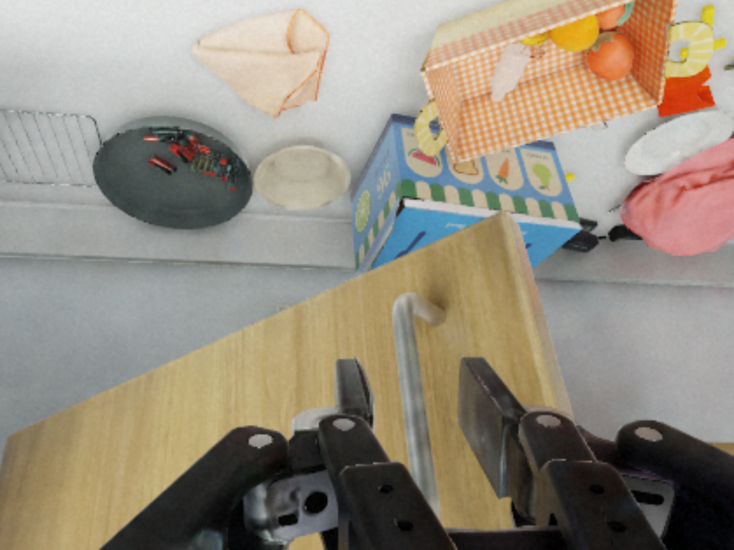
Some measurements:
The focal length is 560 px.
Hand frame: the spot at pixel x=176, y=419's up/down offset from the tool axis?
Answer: Shift 3.5 in down to line up.
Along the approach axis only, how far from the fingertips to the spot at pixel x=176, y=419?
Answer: 5.7 in along the approach axis.
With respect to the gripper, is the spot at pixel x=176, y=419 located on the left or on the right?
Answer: Pretty sure it's left.
